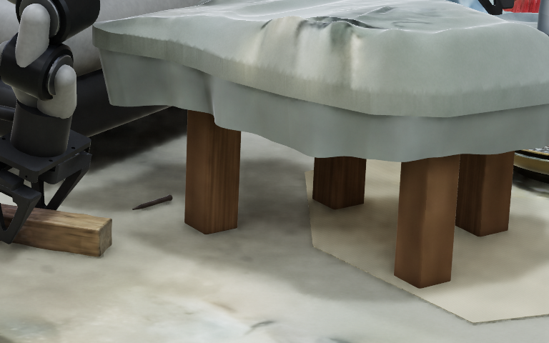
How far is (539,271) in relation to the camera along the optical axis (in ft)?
6.730

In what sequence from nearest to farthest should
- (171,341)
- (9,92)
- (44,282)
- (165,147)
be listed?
(171,341) < (44,282) < (9,92) < (165,147)

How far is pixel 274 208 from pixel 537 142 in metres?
0.360

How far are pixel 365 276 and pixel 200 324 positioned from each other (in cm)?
20.8

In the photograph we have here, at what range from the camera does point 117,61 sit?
204.7cm

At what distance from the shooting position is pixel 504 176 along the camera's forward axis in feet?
6.988

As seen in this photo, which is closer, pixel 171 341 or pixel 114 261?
pixel 171 341

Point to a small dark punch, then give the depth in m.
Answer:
[165, 199], 2.198 m

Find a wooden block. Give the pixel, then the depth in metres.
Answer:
(78, 226), 2.038 metres

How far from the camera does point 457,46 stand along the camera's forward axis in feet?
6.171

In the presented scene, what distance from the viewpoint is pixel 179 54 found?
200.5cm

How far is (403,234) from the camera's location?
200.1 cm

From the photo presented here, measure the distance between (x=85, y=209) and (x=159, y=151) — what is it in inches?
8.23

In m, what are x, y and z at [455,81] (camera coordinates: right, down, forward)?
(0.167, -0.083, 1.878)

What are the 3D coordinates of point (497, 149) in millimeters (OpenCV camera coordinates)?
(212, -21, 1938)

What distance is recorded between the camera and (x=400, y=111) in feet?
6.163

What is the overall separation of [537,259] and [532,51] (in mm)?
257

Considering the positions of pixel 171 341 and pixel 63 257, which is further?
pixel 63 257

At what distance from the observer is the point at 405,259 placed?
2.005m
